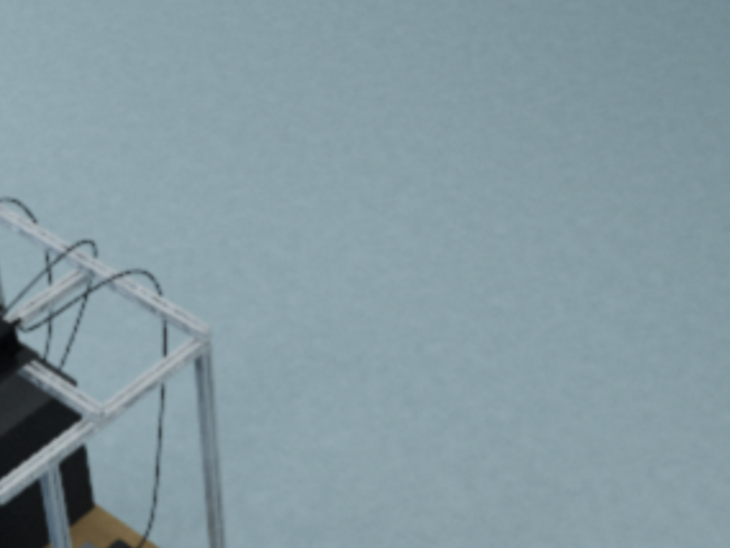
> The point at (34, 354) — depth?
From the viewpoint of this photo, the point at (34, 354) is 7.6 ft away.
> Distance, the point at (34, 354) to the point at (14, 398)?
A string stretched from the point at (34, 354) to the point at (14, 398) would measure 1.1 ft.
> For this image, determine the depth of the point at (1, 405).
As far as I can tell, the point at (1, 405) is 8.5 ft from the camera.
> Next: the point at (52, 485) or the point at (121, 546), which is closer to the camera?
Out of the point at (52, 485) and the point at (121, 546), closest to the camera is the point at (52, 485).
